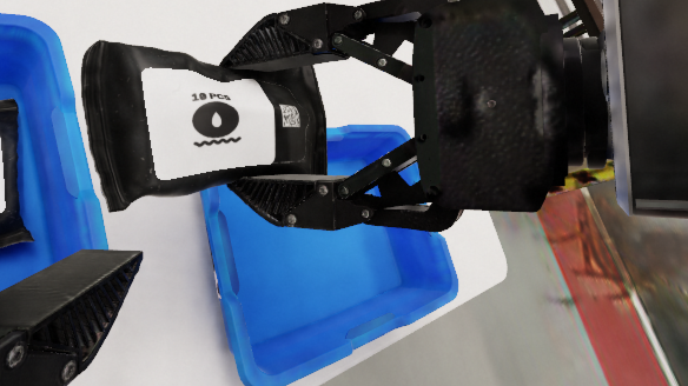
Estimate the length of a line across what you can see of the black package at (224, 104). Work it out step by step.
Real size ≈ 13.3 cm
Endpoints: (87, 129), (319, 88)
Size in pixels = √((319 − 87)² + (129 − 88)²) = 236 px
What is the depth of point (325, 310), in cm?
48.4
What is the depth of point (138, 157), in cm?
19.5
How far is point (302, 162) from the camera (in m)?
0.240
